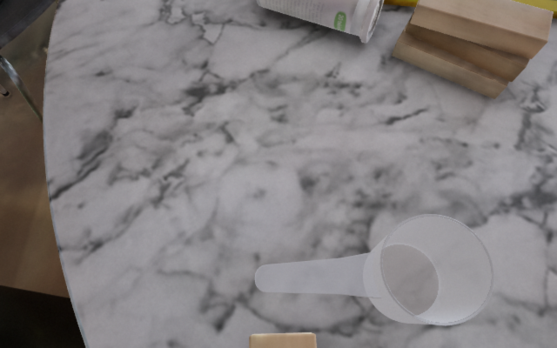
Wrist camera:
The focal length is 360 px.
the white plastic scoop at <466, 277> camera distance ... 17.3 centimeters
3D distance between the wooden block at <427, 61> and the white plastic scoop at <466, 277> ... 14.5 centimeters
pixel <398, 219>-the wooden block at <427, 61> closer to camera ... Pixel <398, 219>
